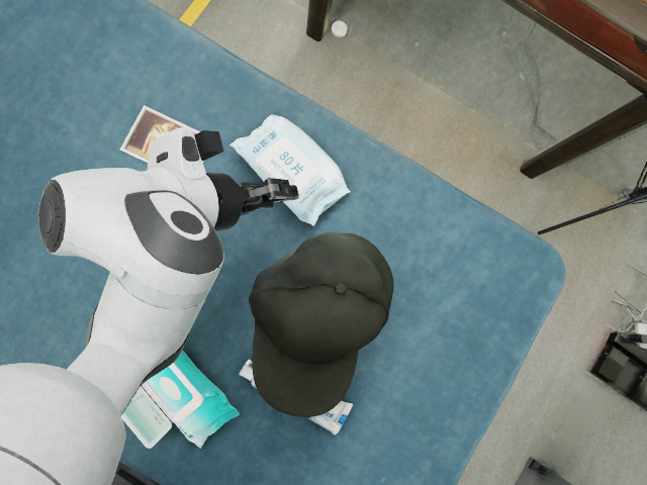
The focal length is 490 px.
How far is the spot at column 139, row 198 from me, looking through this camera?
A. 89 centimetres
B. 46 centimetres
B
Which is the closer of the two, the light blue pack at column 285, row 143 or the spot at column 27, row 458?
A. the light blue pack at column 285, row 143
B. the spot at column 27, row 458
B
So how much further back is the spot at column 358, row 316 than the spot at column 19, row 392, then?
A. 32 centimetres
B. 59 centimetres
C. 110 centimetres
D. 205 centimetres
A
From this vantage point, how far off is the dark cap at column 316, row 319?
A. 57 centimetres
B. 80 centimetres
A
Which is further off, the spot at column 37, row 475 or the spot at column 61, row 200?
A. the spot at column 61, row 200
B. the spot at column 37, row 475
A
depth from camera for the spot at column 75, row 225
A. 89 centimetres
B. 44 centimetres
B
